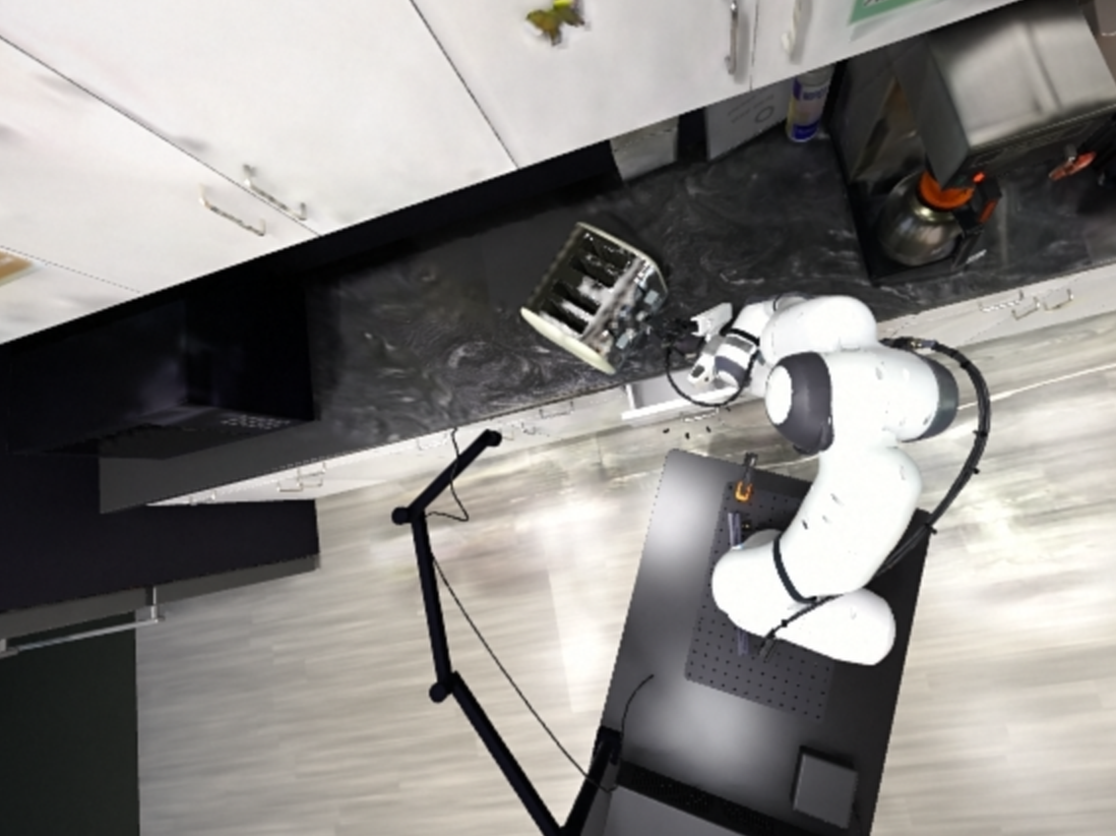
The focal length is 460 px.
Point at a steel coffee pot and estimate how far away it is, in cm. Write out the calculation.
Pixel: (926, 211)
Edge pixels: (886, 200), (977, 239)
Size in the image = √((977 - 886)² + (239 - 200)²) = 99 px
Real size ≈ 20.0 cm
Distance from the camera = focal length · real size / size in the image = 460 · 20.0 / 99 = 92.9 cm
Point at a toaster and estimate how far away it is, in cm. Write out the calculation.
Pixel: (571, 294)
Edge pixels: (565, 347), (630, 246)
Size in the image = √((630 - 565)² + (347 - 246)²) = 120 px
Real size ≈ 27.4 cm
Distance from the camera = focal length · real size / size in the image = 460 · 27.4 / 120 = 105.0 cm
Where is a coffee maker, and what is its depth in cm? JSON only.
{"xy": [894, 119], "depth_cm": 92.1}
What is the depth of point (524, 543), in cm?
204.6
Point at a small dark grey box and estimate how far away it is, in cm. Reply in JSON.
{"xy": [833, 783], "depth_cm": 94.3}
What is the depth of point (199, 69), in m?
0.545
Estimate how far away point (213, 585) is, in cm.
174.6
